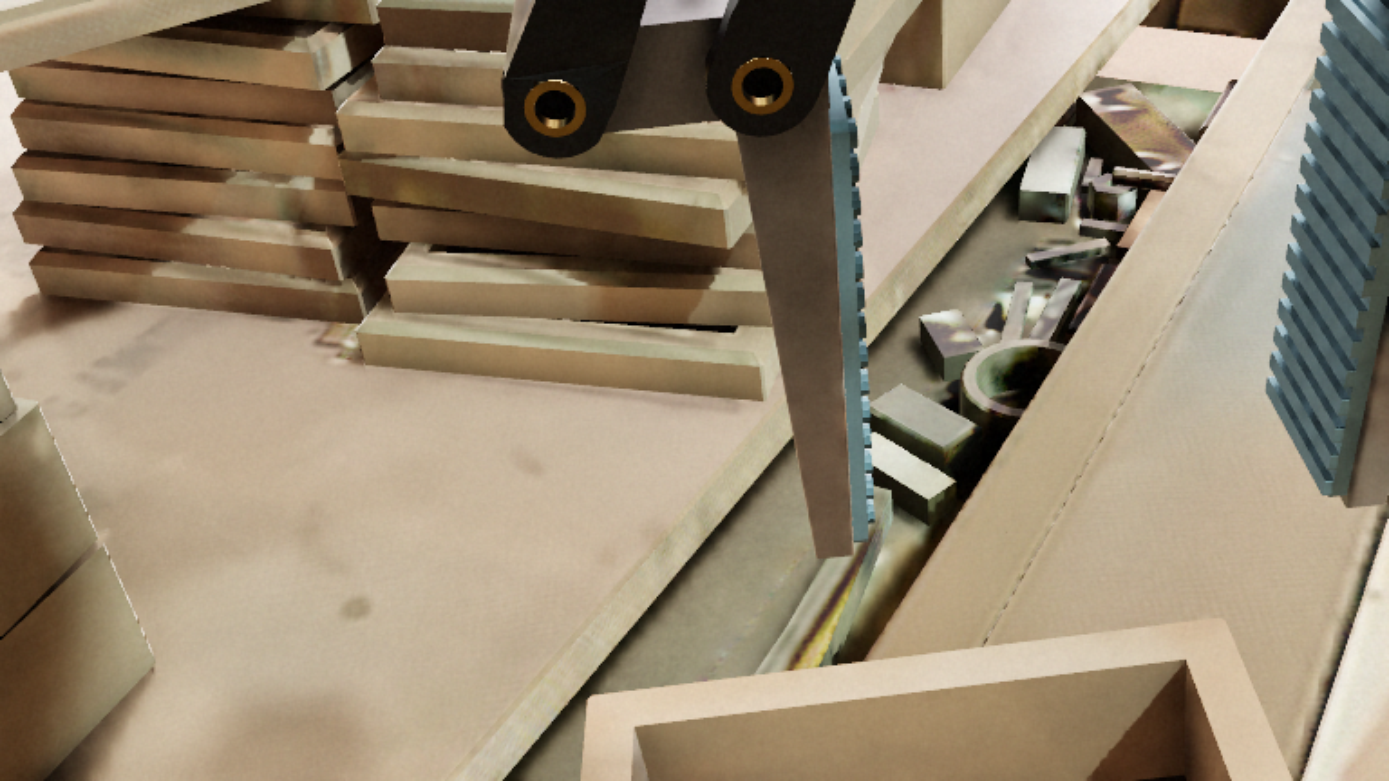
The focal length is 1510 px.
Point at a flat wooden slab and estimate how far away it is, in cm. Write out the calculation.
Pixel: (610, 208)
Edges: (540, 222), (548, 166)
Size in pixels = sqrt((548 - 540)^2 + (222 - 166)^2) = 57 px
Physical size ≈ 1.7 cm
Distance from the camera = focal length * physical size / size in pixels = 1510 * 1.7 / 57 = 45.0 cm
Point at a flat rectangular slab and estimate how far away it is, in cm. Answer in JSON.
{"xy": [71, 226], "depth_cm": 51.4}
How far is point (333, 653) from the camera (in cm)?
37.2
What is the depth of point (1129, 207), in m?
0.650
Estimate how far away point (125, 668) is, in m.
0.365
